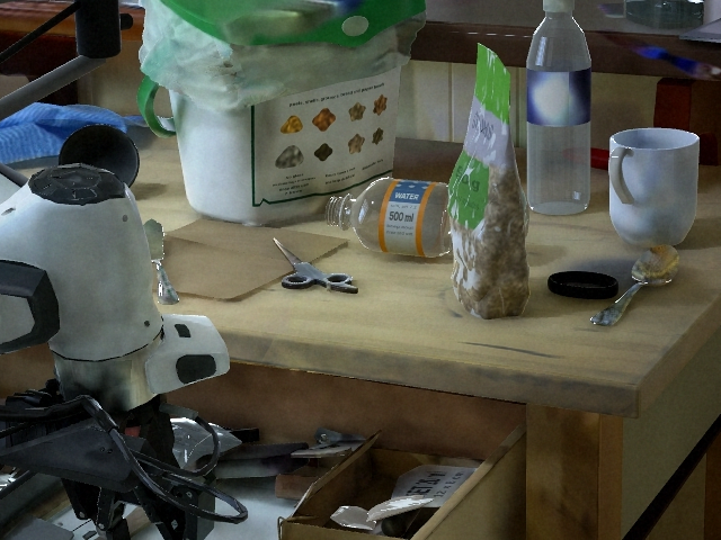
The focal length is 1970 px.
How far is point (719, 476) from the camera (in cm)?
209.1
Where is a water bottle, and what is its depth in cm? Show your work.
Pixel: (562, 43)
Endpoints: (526, 107), (591, 107)
Size in the image = 591 - 526 = 65 px
Real size ≈ 6.2 cm
Distance from the camera = focal length × real size / size in the image = 1970 × 6.2 / 65 = 187.9 cm
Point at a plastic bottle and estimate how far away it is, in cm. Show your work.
Pixel: (379, 214)
Endpoints: (387, 252), (394, 179)
Size in the image = √((394 - 387)² + (252 - 179)²) = 73 px
Real size ≈ 6.8 cm
Distance from the camera = focal length × real size / size in the image = 1970 × 6.8 / 73 = 183.5 cm
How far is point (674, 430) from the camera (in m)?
1.799
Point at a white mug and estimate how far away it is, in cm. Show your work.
Pixel: (651, 198)
Endpoints: (609, 187), (697, 187)
Size in the image = 697 - 609 = 88 px
Real size ≈ 7.9 cm
Distance from the camera = focal length × real size / size in the image = 1970 × 7.9 / 88 = 176.9 cm
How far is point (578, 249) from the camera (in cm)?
181.6
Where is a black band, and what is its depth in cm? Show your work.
Pixel: (607, 289)
Endpoints: (547, 285), (619, 285)
Size in the image = 619 - 547 = 72 px
Real size ≈ 6.1 cm
Distance from the camera = focal length × real size / size in the image = 1970 × 6.1 / 72 = 166.9 cm
